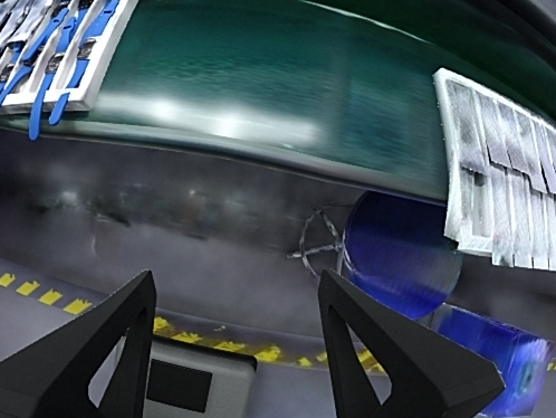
Between point [269, 104] and point [233, 153], the end effector is closest to point [233, 153].
Measured sideways from the fingers, the position of point [34, 134] is 0.299 metres left.
Depth-wise, along the approach, point [34, 134] lies in front of the fingers by 0.298 metres.
